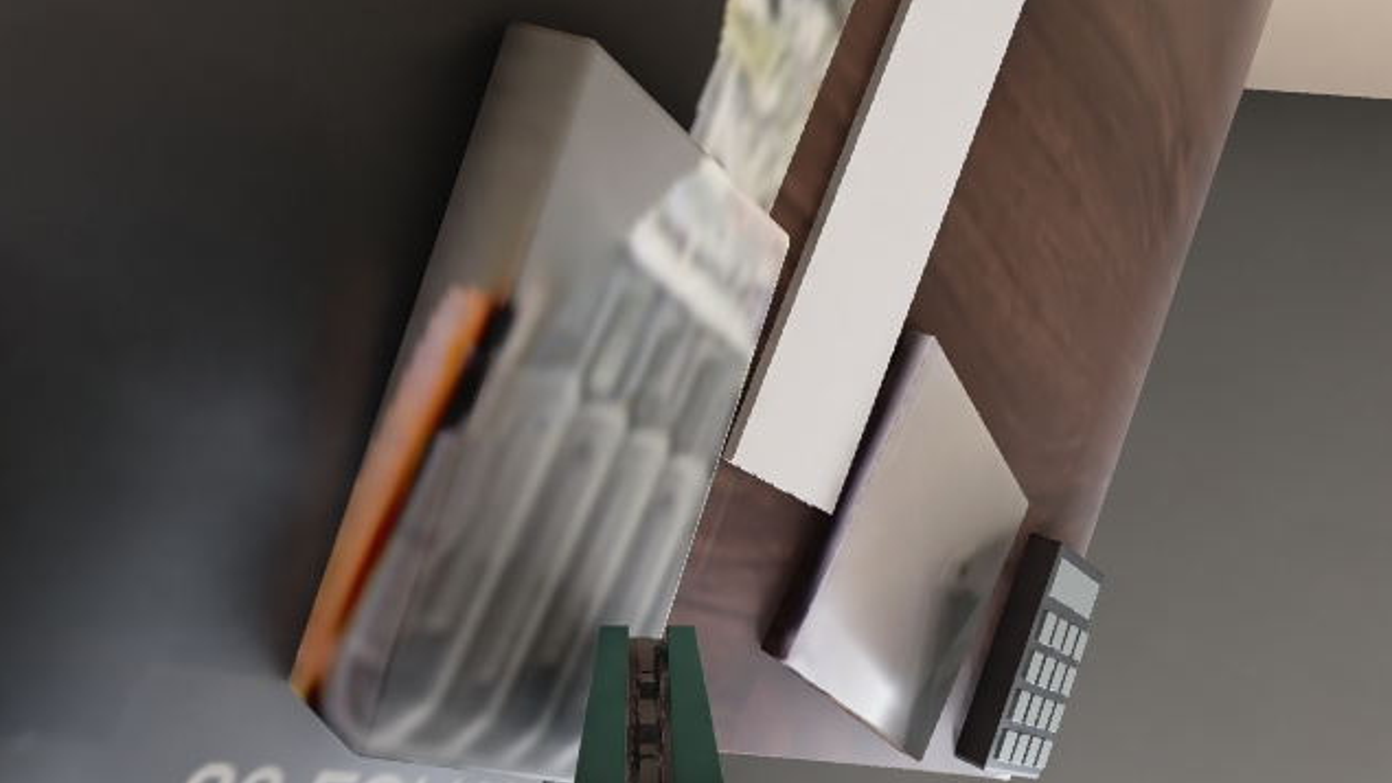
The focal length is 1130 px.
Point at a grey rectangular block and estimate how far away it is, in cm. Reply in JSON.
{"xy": [485, 665], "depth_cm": 14.9}
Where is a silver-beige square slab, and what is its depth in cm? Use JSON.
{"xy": [891, 591], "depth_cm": 30.6}
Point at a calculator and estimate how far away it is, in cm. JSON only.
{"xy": [1005, 691], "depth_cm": 39.2}
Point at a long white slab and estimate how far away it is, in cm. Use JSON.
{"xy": [864, 277], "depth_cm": 26.9}
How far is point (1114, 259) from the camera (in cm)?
41.6
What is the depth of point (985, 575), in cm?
35.9
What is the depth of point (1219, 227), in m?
0.984
